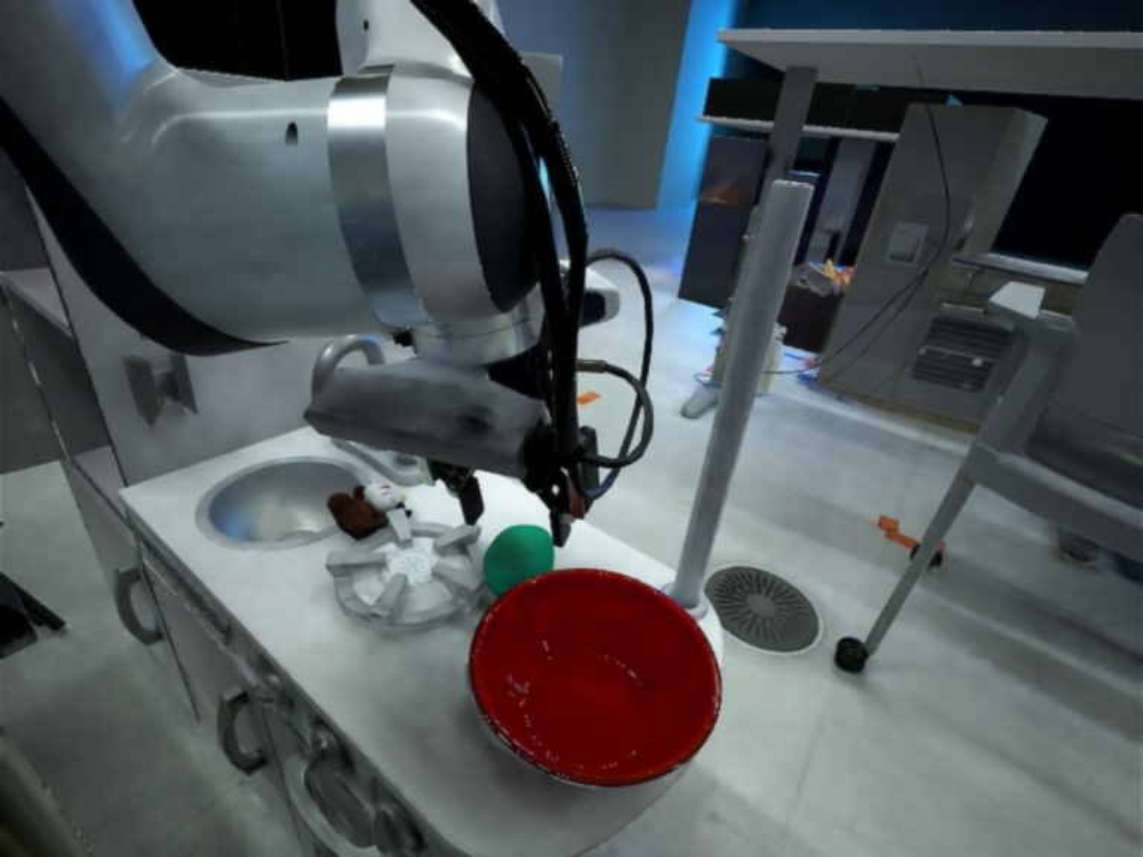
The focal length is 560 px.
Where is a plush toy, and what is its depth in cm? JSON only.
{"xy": [362, 524], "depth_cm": 51.7}
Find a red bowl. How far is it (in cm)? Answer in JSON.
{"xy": [607, 674], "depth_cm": 40.1}
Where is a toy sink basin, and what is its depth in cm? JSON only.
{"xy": [244, 514], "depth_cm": 60.8}
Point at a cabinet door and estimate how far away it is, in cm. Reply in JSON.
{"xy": [115, 555], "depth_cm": 70.9}
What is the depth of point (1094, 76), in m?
1.272
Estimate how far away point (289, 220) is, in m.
0.186
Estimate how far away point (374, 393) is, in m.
0.304
